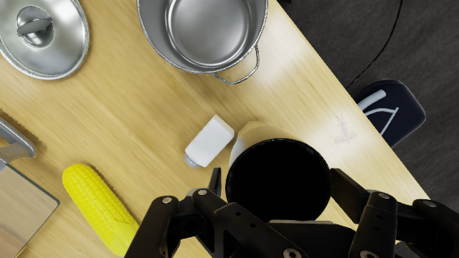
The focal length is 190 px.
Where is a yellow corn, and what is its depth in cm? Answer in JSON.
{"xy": [91, 193], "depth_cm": 25.0}
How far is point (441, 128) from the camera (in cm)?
108.6
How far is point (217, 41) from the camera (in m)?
0.23
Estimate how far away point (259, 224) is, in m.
0.08
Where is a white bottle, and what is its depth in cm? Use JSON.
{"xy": [214, 140], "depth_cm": 22.8}
